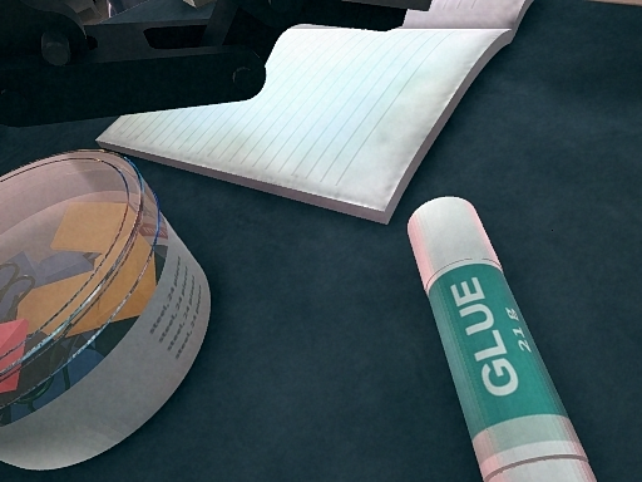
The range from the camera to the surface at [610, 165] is 17.5 centimetres.
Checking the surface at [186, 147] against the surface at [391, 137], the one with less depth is the surface at [391, 137].
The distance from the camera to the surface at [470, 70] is 21.7 centimetres.
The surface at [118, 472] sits 14.8 centimetres from the camera.
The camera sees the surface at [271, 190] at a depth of 21.5 centimetres.
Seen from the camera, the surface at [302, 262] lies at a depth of 18.5 centimetres.
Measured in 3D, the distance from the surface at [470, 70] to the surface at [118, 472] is 21.6 centimetres.
